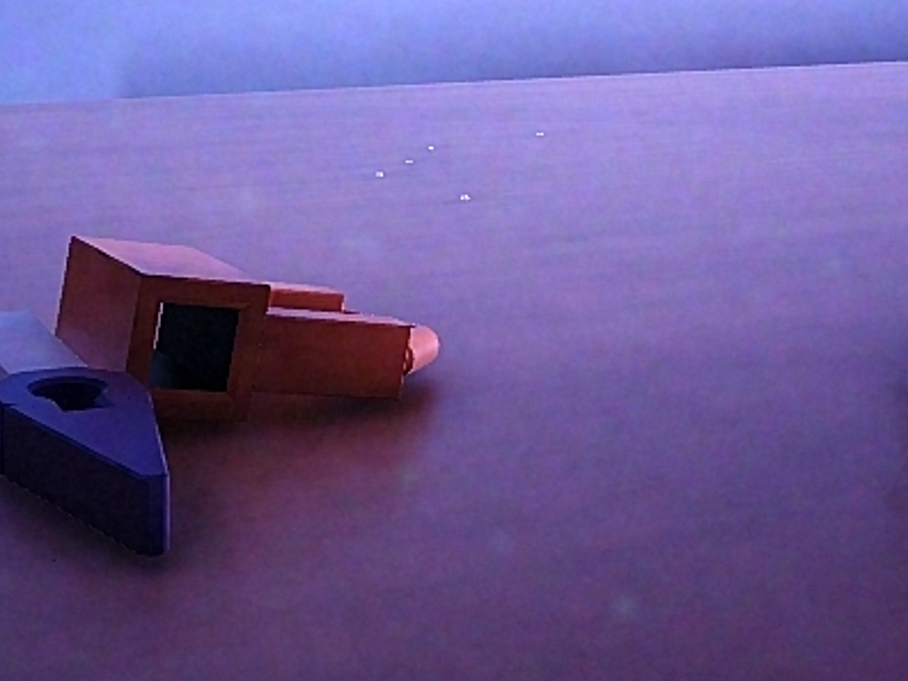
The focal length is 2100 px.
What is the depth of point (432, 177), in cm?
34.8
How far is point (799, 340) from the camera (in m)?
0.251
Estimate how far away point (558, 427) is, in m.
0.213
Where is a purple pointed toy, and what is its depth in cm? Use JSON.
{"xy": [85, 443], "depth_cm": 17.9}
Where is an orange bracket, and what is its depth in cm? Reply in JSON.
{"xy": [274, 326], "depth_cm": 20.9}
